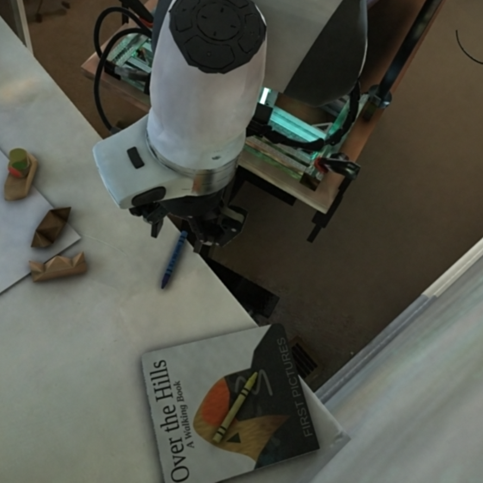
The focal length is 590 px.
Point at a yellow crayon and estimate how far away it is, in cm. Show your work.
Pixel: (242, 395)
Edges: (215, 441), (256, 372)
Span in pixels = √((256 - 215)² + (441 - 372)²) = 80 px
Physical span ≈ 9.2 cm
Distance from the camera = focal length · physical span / span in pixels = 590 · 9.2 / 80 = 67.8 cm
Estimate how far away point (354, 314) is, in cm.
200.8
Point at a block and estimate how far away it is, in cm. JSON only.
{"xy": [77, 265], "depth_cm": 72.8}
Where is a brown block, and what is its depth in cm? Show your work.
Pixel: (41, 234)
Edges: (37, 247), (63, 207)
Span in pixels = √((63 - 37)² + (247 - 207)²) = 48 px
Physical span ≈ 6.0 cm
Distance from the camera = focal length · physical span / span in pixels = 590 · 6.0 / 48 = 73.8 cm
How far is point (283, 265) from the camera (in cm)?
202.6
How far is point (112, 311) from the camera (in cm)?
73.1
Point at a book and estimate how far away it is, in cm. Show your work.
Pixel: (186, 434)
Edges: (153, 424), (302, 389)
Span in pixels = √((302 - 153)² + (424 - 389)²) = 153 px
Physical span ≈ 18.0 cm
Distance from the camera = focal length · physical span / span in pixels = 590 · 18.0 / 153 = 69.4 cm
